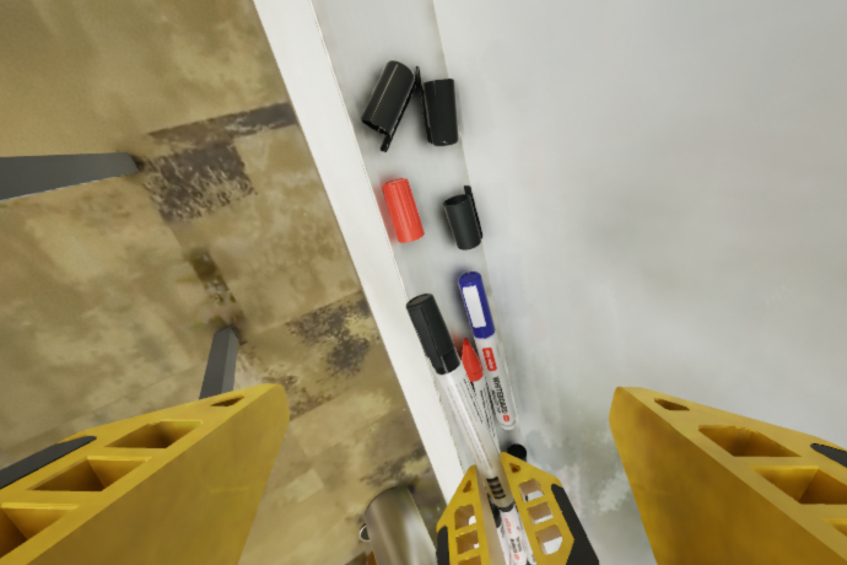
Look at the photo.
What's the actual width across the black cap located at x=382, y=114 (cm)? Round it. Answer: 2 centimetres, roughly.
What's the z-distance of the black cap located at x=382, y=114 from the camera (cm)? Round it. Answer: Roughly 16 centimetres from the viewpoint.
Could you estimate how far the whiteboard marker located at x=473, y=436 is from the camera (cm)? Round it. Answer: I'd say 19 centimetres.
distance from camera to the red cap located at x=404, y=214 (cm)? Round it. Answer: Around 18 centimetres.
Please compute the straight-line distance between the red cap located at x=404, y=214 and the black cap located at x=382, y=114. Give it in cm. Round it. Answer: That's roughly 5 centimetres.
